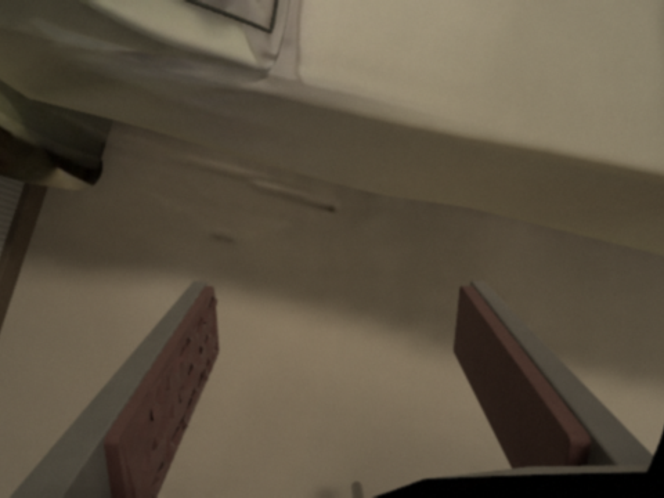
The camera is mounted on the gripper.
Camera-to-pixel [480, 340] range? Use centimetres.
approximately 9.7 centimetres
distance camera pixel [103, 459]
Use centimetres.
approximately 6.0 centimetres
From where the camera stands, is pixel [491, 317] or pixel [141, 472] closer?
pixel [141, 472]
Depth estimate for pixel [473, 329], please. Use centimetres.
approximately 10.1 centimetres
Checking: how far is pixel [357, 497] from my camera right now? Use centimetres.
approximately 69.1 centimetres
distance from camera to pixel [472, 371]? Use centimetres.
approximately 10.2 centimetres
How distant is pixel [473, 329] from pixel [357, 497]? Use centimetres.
approximately 69.5 centimetres
